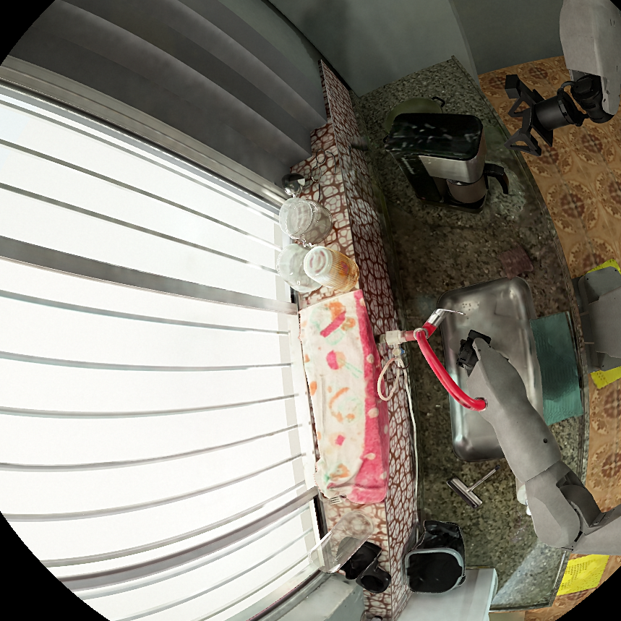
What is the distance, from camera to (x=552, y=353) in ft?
1.813

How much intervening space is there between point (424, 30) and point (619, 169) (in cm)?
160.8

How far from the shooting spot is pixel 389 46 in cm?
77.5

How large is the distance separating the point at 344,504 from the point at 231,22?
1316 mm

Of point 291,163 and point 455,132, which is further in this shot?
point 291,163

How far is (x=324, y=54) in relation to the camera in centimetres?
83.8

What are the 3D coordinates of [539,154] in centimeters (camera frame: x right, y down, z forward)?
(41.7, -28.0, 31.9)

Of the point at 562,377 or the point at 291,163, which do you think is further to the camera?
the point at 291,163

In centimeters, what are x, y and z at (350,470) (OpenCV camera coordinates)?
(9.0, 39.5, 59.8)

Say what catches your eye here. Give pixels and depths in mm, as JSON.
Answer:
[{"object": "clear jar", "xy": [296, 212], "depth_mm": 626}, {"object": "green cloth", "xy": [561, 353], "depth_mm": 535}, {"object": "pink printed towel", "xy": [345, 332], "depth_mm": 645}, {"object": "amber ribbed jar", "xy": [332, 272], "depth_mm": 557}, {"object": "black waste bin", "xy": [440, 552], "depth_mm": 498}, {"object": "white water dispenser", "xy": [467, 570], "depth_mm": 544}]

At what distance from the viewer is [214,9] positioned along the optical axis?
368 mm

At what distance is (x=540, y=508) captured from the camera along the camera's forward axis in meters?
0.266

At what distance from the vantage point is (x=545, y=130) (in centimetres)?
28.1

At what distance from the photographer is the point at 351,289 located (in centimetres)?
65.4

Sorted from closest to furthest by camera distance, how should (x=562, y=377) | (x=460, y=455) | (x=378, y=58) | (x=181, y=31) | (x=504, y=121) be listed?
(x=181, y=31) → (x=562, y=377) → (x=460, y=455) → (x=378, y=58) → (x=504, y=121)

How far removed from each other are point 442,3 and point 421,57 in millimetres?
315

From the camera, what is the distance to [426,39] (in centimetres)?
70.4

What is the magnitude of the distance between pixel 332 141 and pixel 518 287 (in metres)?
0.763
